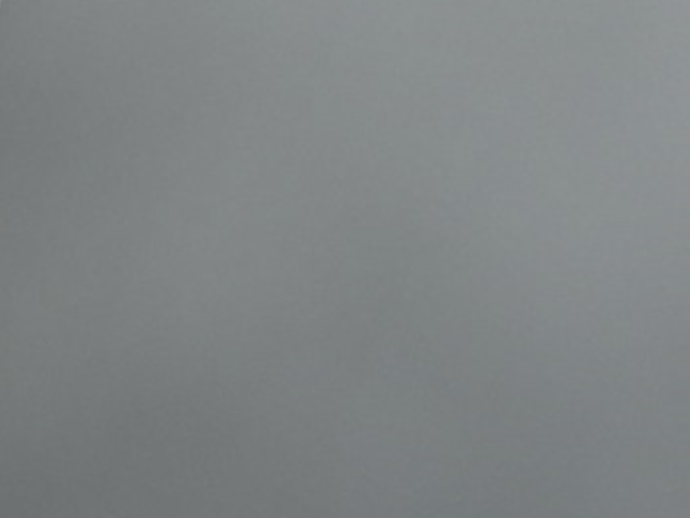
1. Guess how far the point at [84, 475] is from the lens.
366 cm
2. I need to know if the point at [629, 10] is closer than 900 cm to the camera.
yes
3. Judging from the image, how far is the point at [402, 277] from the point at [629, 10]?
27 cm
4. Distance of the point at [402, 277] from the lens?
359 cm
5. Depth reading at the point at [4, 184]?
358 cm
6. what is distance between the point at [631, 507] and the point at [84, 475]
41 cm
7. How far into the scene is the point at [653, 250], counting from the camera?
357 cm
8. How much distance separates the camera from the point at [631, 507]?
364 cm
